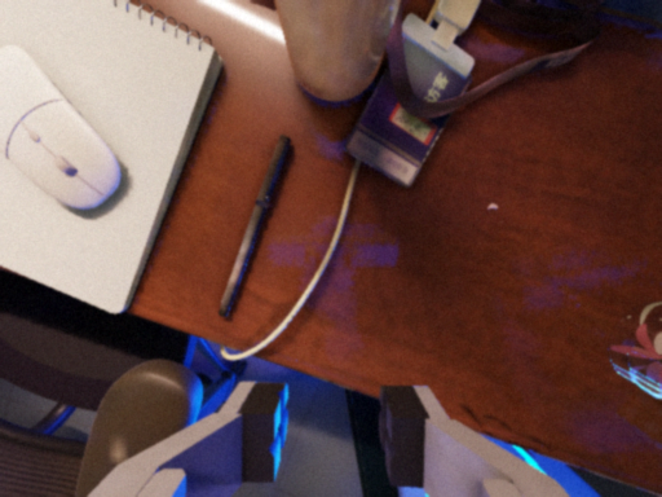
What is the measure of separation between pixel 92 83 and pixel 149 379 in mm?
287

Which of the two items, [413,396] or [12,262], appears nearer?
[413,396]

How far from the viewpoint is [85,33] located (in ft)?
0.55

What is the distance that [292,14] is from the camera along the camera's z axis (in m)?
0.11

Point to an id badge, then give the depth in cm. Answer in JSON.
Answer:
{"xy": [389, 149], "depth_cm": 18.6}

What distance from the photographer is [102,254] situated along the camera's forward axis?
194 millimetres

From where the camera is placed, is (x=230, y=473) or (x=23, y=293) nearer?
(x=230, y=473)

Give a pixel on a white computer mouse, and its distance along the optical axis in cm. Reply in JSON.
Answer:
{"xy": [42, 140], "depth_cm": 16.1}

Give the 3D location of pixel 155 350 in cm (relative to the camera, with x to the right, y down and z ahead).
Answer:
(-36.4, 21.1, 52.1)

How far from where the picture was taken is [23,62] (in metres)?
0.16

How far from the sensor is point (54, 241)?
0.632 ft

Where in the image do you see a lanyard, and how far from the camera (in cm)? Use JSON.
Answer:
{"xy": [535, 18], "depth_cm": 16.7}

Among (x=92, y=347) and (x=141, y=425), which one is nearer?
(x=141, y=425)

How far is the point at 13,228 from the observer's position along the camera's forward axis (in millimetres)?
191

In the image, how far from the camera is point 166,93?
0.570ft

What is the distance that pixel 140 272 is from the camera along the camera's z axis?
0.20 metres

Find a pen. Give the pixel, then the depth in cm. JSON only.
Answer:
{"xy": [283, 145], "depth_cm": 18.2}

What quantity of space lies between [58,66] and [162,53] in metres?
0.07

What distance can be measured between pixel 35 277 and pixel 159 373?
0.15m

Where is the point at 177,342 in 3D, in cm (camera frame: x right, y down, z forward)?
(-31.4, 19.2, 51.3)

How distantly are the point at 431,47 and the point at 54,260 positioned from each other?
32.3 centimetres
